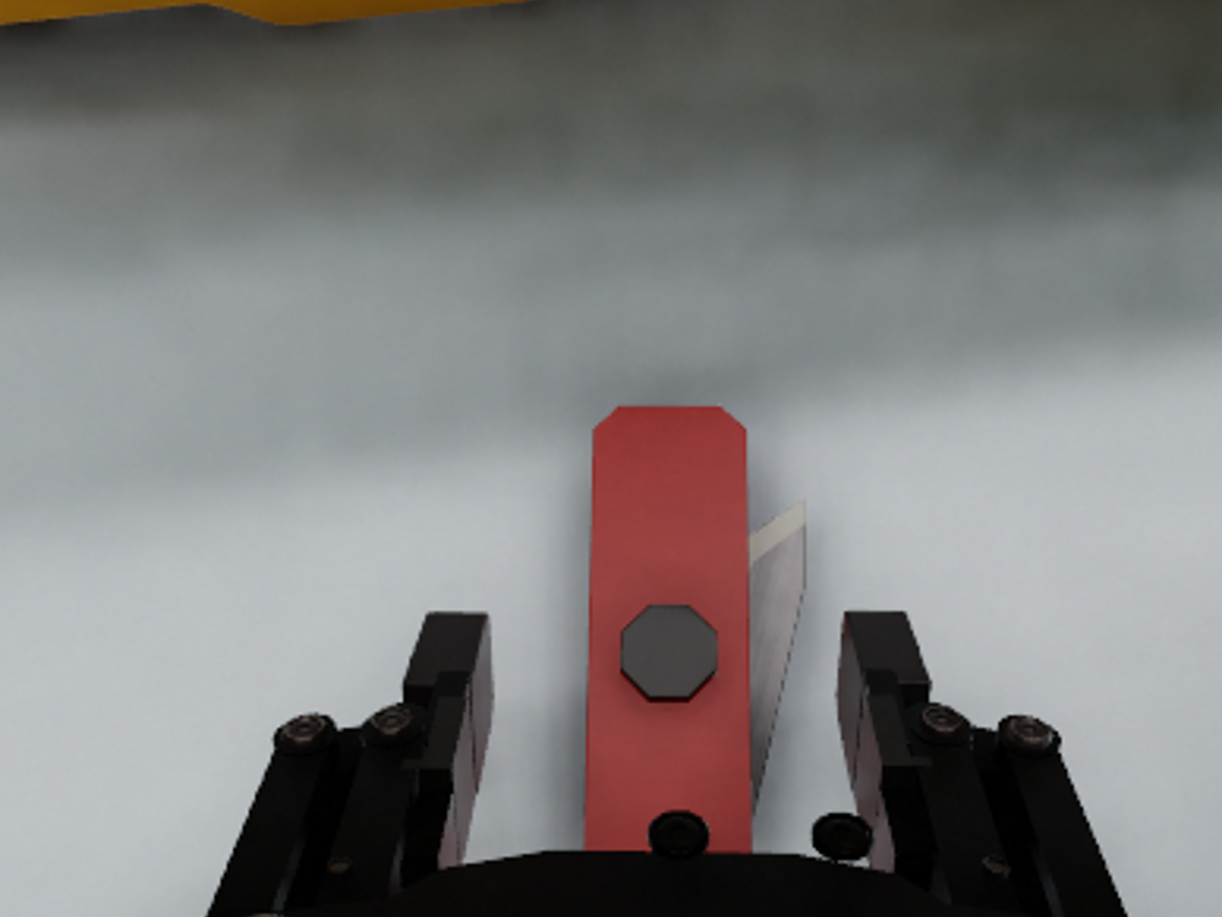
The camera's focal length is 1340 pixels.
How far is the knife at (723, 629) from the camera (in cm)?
20.7
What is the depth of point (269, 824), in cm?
14.0
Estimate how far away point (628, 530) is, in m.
0.204
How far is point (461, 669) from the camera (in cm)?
16.6
